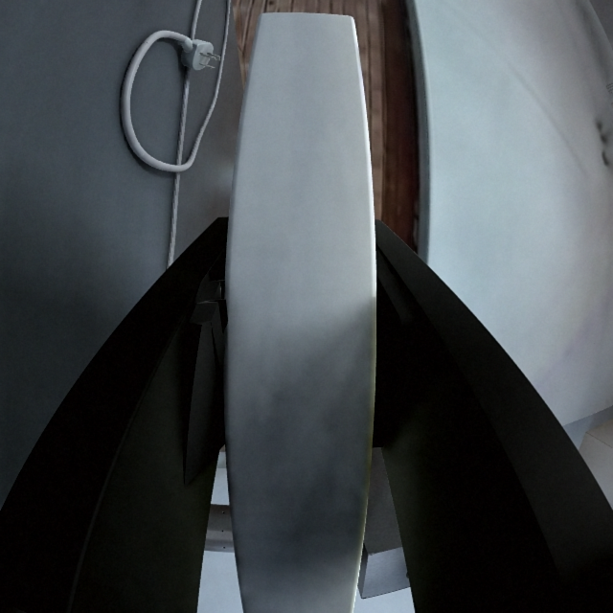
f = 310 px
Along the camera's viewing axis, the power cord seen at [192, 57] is 24 cm out.
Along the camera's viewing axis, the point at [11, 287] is 9 cm out.
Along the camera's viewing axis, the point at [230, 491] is 4 cm out.
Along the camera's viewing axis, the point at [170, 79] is 23 cm out.
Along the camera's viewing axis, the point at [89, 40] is 10 cm out.
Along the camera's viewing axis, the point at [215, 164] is 54 cm out.
